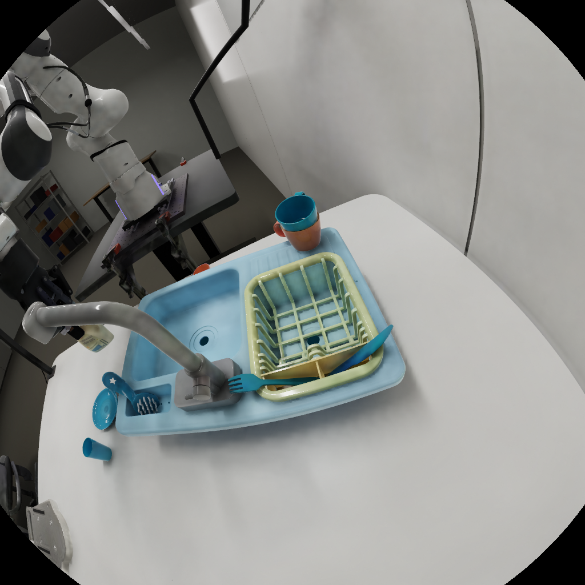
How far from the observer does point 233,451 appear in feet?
0.97

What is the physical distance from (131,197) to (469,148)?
2.608 ft

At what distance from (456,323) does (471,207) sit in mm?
197

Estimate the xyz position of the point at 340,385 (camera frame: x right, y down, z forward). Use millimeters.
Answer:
(47, 90, 227)

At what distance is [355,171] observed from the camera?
0.68m

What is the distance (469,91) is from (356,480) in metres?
0.53

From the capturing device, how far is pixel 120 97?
38.4 cm

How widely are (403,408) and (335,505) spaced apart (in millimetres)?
151

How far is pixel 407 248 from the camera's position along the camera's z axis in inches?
17.61

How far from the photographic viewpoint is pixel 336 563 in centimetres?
16.4

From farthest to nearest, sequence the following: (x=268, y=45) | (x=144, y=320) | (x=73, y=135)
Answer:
(x=268, y=45) → (x=73, y=135) → (x=144, y=320)

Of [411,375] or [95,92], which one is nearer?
[411,375]

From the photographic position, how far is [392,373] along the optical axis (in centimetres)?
21.8

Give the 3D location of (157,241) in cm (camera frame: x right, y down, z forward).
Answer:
(-34.4, -13.1, 56.4)

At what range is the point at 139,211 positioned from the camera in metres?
0.60

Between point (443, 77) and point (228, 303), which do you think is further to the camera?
point (228, 303)

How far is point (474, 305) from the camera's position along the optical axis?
1.077 ft
